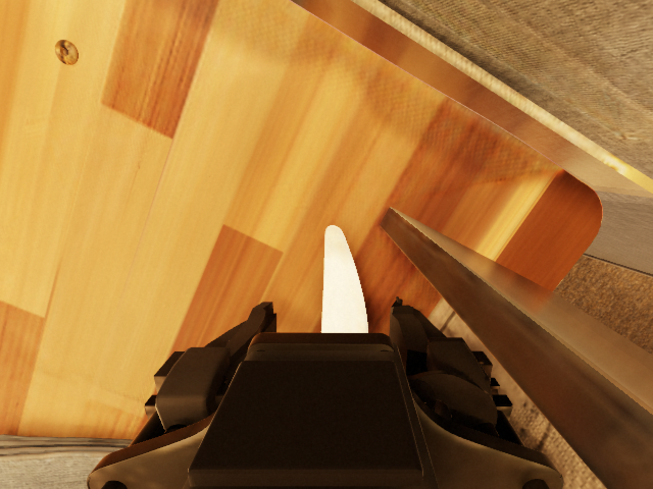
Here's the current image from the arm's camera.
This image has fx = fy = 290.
the toy knife in-plane TCP correction = Right: 0.1 inches; up: 0.3 inches
required TCP move to reach point column 167, row 10 = Left: 2.3 inches; up: 4.6 inches; forward: 0.7 inches
sideways offset of point column 466, row 180 from fingertips = Right: 2.3 inches
sensor-to-toy knife distance = 5.2 inches
depth at point column 466, row 180 = 4.9 inches
